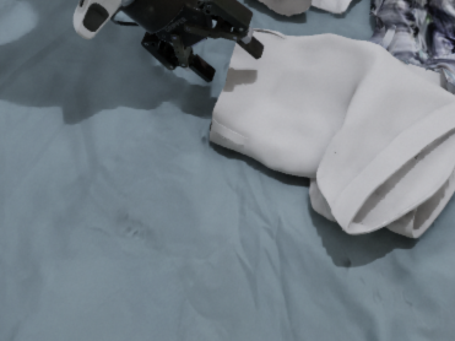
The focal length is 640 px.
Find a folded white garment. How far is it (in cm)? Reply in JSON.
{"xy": [391, 161], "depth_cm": 71.5}
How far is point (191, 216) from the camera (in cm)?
74.6
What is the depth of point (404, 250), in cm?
72.7
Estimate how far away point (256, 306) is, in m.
0.689
